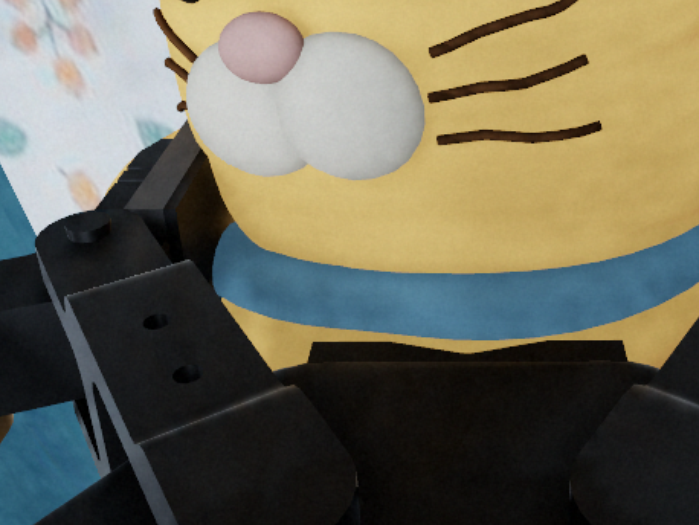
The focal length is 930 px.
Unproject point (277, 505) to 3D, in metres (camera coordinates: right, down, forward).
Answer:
(-0.004, 0.016, 0.064)

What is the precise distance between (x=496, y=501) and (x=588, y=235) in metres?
0.043

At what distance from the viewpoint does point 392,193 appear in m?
0.109

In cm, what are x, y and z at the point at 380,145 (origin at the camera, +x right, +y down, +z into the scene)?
(0.3, -1.3, 10.1)

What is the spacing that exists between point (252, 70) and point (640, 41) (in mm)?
43

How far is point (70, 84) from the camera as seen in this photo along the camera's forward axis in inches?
17.53

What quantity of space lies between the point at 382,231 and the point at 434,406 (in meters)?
0.035

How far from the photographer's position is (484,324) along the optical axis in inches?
4.44

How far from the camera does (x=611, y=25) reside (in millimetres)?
95

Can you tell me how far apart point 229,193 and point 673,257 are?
2.43 inches

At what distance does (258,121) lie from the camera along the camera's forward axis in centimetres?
10.7

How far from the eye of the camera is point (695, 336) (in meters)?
0.079

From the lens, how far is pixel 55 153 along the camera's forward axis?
1.560 ft

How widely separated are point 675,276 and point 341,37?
5.0 cm

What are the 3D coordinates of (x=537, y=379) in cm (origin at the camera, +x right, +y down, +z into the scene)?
(1.7, 1.1, 8.6)

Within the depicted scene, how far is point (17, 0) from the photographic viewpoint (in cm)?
43.8

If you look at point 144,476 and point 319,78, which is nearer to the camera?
point 144,476

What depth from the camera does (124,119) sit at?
0.437 metres

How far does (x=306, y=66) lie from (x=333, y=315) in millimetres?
36

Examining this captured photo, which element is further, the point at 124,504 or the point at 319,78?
the point at 319,78
